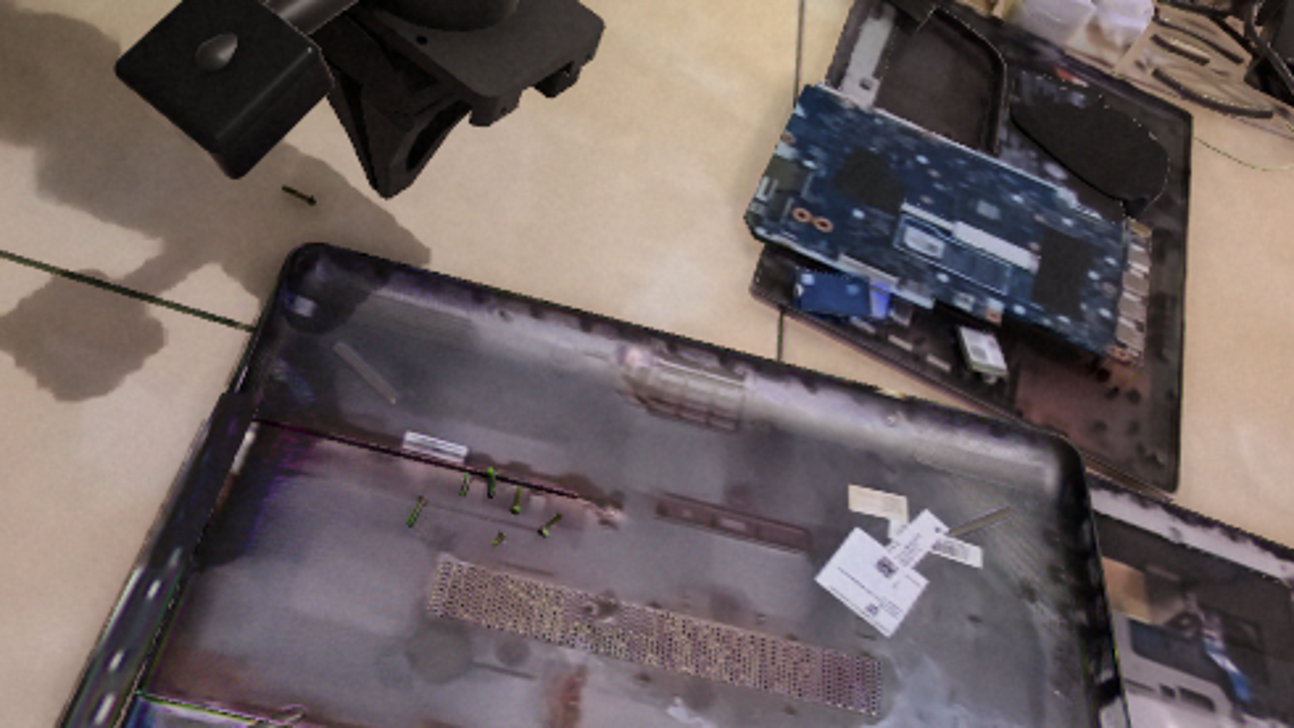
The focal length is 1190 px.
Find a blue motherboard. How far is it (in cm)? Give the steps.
Pixel: (828, 214)
Opposite edges: (772, 153), (1146, 317)
Size in pixels = √((1146 − 772)² + (317 − 153)²) = 408 px
Physical size ≈ 20.1 cm
Depth = focal length × physical size / size in pixels = 1190 × 20.1 / 408 = 58.6 cm
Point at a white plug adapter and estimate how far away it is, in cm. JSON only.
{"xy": [1076, 3], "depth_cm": 74.9}
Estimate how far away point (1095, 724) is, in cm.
43.7
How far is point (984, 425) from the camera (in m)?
0.508
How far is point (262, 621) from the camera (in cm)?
38.4
